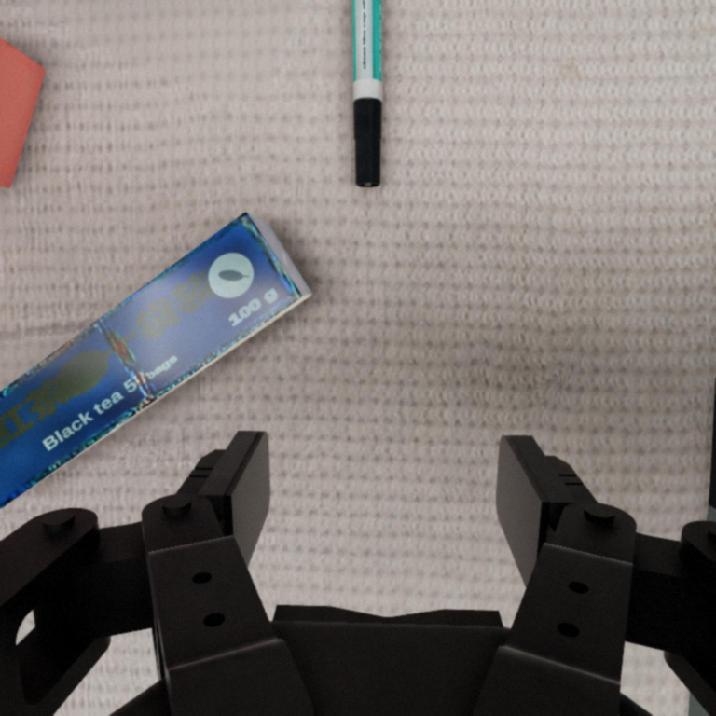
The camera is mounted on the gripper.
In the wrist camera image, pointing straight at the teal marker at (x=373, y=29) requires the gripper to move up.
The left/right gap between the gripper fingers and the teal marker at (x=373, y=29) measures 0.5 centimetres to the left.
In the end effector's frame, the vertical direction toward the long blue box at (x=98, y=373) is down.
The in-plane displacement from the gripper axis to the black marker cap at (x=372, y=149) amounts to 0.5 centimetres to the left and 9.1 centimetres up.
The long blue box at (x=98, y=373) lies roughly 21.3 centimetres from the fingertips.
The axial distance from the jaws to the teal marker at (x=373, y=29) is 21.7 centimetres.
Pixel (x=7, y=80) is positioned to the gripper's left.
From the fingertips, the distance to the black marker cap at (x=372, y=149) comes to 22.7 centimetres.
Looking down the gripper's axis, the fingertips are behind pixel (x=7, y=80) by 20.0 centimetres.
